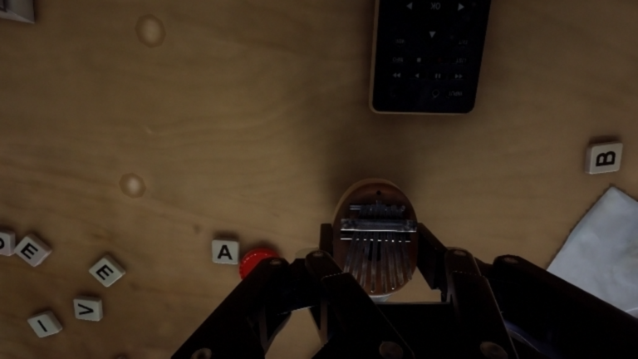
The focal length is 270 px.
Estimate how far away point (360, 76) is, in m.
0.164
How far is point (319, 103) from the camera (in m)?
0.169
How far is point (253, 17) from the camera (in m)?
0.157
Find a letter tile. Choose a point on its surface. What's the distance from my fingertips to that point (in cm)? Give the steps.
Where the fingertips would meet: at (370, 235), depth ≈ 16.9 cm
Letter tile: at (606, 155), depth ≈ 16.9 cm
Forward = object depth − fingertip depth = 16.9 − 16.9 = 0.0 cm
Right of the fingertips ≈ 14.9 cm
Down from the fingertips ≈ -5.0 cm
Straight-line distance = √(forward² + right² + down²) = √(0.0² + 14.9² + (-5.0)²) = 15.7 cm
